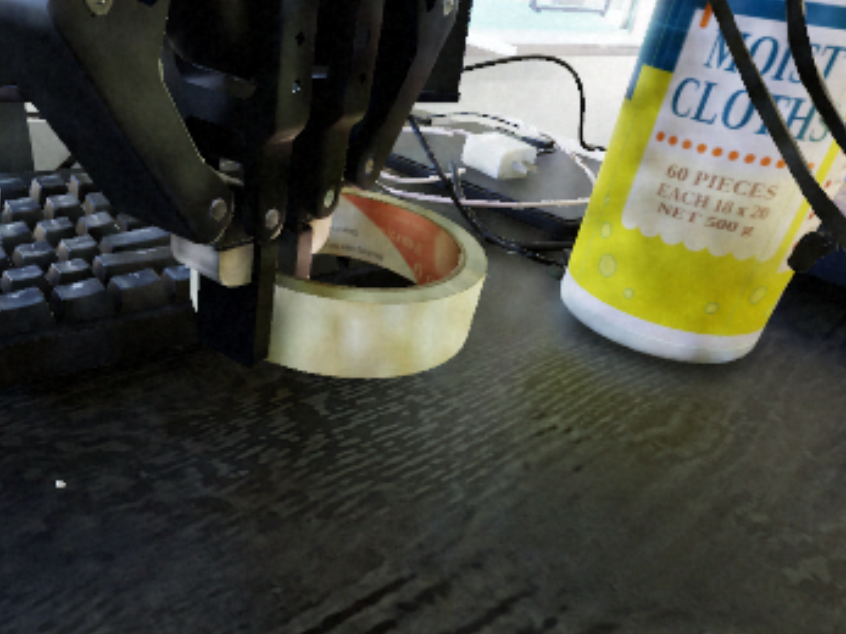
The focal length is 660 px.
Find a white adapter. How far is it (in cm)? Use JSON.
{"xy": [503, 162], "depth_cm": 53.2}
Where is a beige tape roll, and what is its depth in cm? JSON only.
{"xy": [444, 296], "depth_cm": 18.2}
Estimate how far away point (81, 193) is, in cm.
34.6
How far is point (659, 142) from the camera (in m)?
0.305
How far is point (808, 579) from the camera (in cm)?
22.6
